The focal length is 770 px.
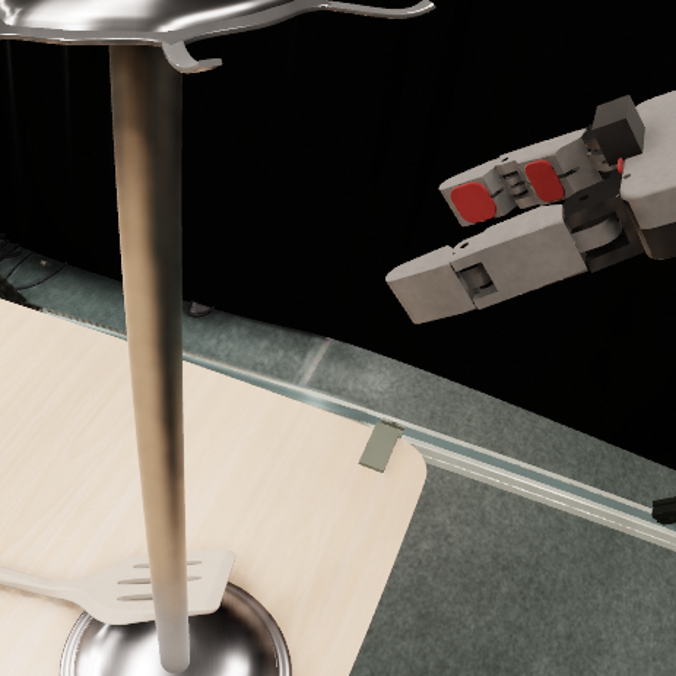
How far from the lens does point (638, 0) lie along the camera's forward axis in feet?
3.47

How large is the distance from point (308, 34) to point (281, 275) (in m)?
0.53

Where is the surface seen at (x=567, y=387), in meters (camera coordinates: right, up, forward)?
(0.475, -0.092, 1.540)

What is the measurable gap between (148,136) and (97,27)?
1.71 inches

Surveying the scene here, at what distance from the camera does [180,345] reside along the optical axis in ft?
0.79

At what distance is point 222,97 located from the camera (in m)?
1.39

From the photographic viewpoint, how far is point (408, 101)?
52.36 inches

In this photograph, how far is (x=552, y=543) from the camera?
1366 millimetres

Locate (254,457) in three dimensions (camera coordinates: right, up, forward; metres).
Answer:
(-0.062, -0.090, 0.567)

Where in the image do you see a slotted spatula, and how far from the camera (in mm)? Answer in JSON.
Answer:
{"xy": [111, 589], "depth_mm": 443}

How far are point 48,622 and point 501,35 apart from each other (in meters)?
1.09

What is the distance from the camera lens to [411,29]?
1241mm

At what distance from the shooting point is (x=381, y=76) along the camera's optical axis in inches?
50.42

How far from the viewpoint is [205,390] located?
611 millimetres

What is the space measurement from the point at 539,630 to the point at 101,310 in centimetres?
114.1
